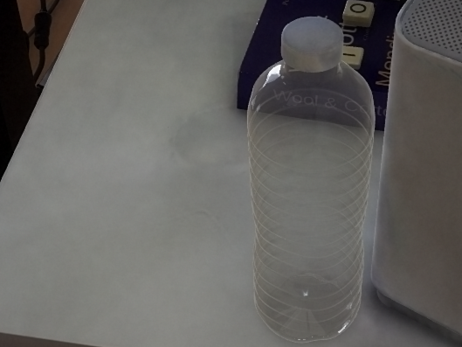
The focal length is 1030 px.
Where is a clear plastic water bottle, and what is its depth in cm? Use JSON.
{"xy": [301, 128], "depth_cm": 46.5}
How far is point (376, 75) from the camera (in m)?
0.69
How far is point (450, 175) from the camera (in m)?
0.49
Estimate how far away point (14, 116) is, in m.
1.26
